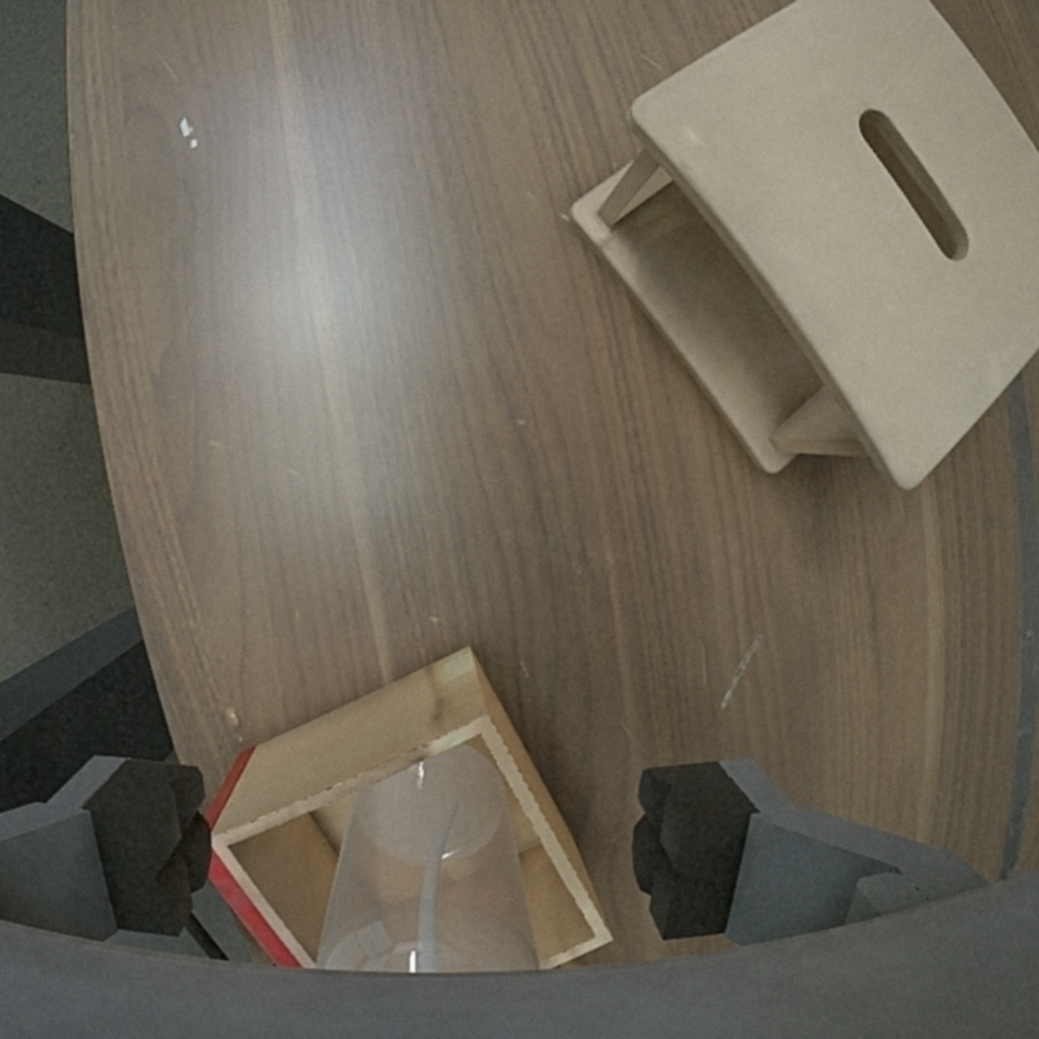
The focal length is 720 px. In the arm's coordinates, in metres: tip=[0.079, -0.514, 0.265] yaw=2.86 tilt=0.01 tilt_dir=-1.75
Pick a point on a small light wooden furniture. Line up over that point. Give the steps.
Small light wooden furniture: pixel (924, 279)
Going straight down, the gripper lands at: (431, 555)
Error right in the image: about 0.160 m
Error up in the image: about 0.108 m
Image right, in the arm's axes = (cos(yaw), sin(yaw)) = (cos(2.86), sin(2.86)) = (-0.961, 0.278)
Image up, in the arm's axes = (-sin(yaw), cos(yaw)) = (-0.278, -0.961)
Move = error right * image right + error up * image up = 0.160 * (-0.961, 0.278) + 0.108 * (-0.278, -0.961) = (-0.184, -0.059) m
Target = tip + move = (0.079, -0.514) + (-0.184, -0.059) = (-0.105, -0.573) m
Distance to move = sqrt((-0.184)^2 + (-0.059)^2) = 0.193 m
Lined up already (within 0.02 m)? 0.193 >= 0.02, so no
